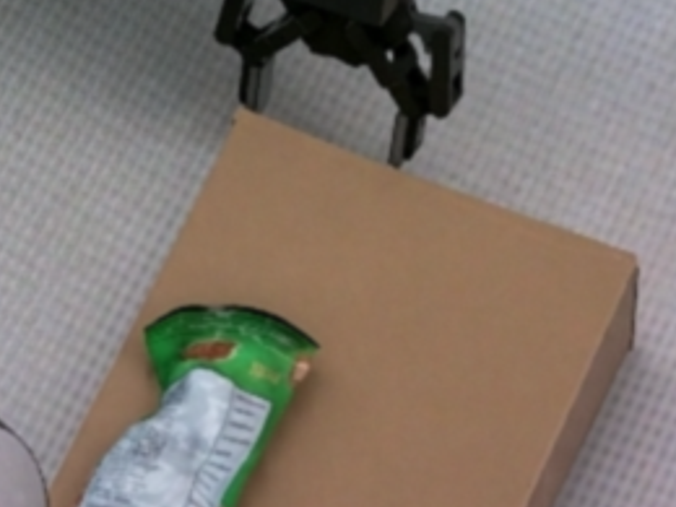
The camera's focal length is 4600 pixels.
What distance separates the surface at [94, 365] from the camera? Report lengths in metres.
about 2.77 metres

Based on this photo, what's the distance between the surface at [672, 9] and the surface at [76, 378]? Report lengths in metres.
about 0.45 metres

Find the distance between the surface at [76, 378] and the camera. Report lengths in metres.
about 2.76 metres

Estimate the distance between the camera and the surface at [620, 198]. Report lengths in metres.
about 2.82 metres

